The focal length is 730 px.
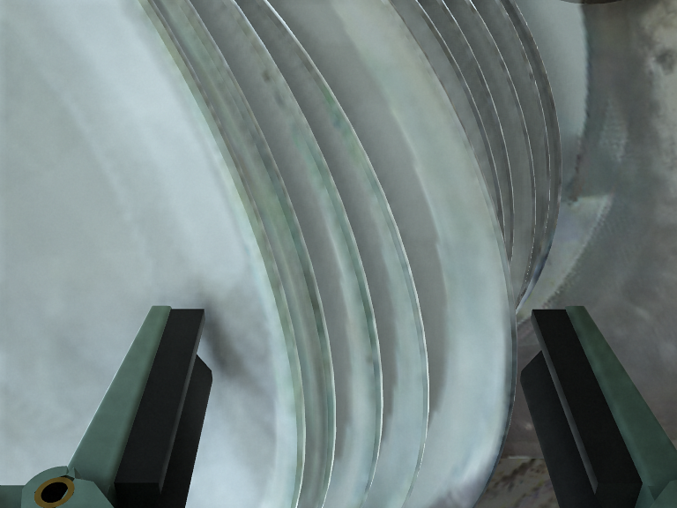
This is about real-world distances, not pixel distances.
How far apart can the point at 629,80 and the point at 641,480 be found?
0.19 meters

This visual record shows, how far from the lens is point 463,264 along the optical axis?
184 millimetres

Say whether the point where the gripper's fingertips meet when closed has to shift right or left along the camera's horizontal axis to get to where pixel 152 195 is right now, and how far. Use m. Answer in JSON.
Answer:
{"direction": "left", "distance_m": 0.049}

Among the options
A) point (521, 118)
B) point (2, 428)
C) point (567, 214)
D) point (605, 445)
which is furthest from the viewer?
point (567, 214)

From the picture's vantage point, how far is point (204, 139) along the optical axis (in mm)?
129

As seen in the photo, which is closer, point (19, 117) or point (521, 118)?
point (19, 117)

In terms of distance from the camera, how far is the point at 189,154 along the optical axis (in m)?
0.14

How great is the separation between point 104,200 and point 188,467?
72 millimetres

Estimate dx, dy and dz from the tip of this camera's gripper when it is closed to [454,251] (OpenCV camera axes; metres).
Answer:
(0.023, -0.015, 0.004)

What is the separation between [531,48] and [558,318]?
13.3 cm

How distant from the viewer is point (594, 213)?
30.6cm

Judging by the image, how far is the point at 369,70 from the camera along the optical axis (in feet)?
0.58

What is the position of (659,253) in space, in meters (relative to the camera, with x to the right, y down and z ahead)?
(0.131, 0.000, 0.296)

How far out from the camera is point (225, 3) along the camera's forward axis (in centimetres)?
14.3

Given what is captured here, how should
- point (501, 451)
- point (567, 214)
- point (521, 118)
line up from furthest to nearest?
point (567, 214)
point (521, 118)
point (501, 451)

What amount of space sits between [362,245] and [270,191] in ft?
0.14

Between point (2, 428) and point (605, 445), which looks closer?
point (605, 445)

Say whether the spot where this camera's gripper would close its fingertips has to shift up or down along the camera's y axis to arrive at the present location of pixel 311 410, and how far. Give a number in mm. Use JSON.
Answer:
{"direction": "down", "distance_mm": 21}

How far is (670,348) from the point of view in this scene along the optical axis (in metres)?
0.31

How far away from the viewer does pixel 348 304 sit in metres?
0.16

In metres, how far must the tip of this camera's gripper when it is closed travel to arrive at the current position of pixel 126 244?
0.06

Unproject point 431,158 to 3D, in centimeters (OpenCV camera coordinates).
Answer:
(2.2, -2.3, 17.5)

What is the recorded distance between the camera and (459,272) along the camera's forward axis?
18.7cm

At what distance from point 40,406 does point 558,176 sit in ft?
0.69

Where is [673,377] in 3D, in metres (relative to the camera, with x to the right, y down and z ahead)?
(0.145, 0.054, 0.315)

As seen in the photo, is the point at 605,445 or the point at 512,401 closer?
the point at 605,445

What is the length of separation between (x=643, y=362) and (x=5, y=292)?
0.26 meters
